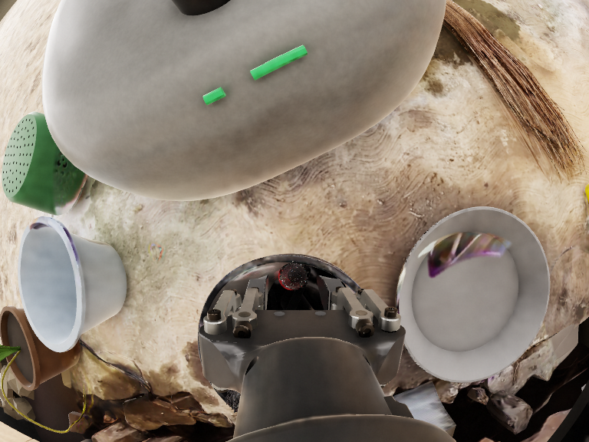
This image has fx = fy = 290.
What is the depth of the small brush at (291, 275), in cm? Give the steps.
Physical span ≈ 2.2 cm
Opposite edges: (278, 275), (306, 275)
Span in the image = 306 - 278 = 28 px
Depth = focal length * physical span / span in the image = 290 * 2.2 / 28 = 22.8 cm
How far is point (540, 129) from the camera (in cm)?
33.7
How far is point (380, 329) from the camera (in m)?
0.120
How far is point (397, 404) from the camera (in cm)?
6.5
